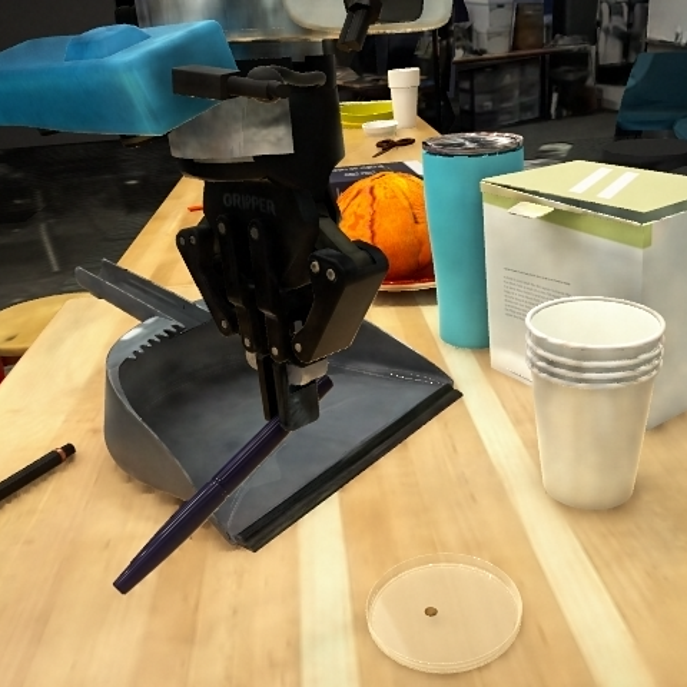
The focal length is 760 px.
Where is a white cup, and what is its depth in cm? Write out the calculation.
Position in the image: (402, 115)
Endpoints: (403, 68), (403, 128)
Span in the image = 128 − 68 = 60 px
True span ≈ 15.1 cm
Depth = focal length × true span / span in the image = 760 × 15.1 / 60 = 191.3 cm
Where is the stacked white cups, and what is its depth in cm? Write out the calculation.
Position in the image: (607, 341)
Endpoints: (595, 296), (595, 509)
Span in the image = 509 − 296 = 213 px
True span ≈ 12.9 cm
Depth = focal length × true span / span in the image = 760 × 12.9 / 213 = 46.0 cm
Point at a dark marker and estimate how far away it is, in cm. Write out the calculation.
Position in the image: (266, 444)
Endpoints: (220, 486), (280, 426)
Span in the image = √((280 − 220)² + (486 − 426)²) = 85 px
True span ≈ 4.1 cm
Depth = focal length × true span / span in the image = 760 × 4.1 / 85 = 36.7 cm
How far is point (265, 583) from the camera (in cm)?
41.6
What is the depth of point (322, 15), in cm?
29.1
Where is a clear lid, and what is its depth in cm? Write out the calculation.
Position in the image: (493, 624)
Endpoints: (366, 613), (522, 613)
Span in the image = 522 − 366 = 156 px
True span ≈ 7.8 cm
Depth = focal length × true span / span in the image = 760 × 7.8 / 156 = 38.0 cm
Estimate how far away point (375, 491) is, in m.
0.49
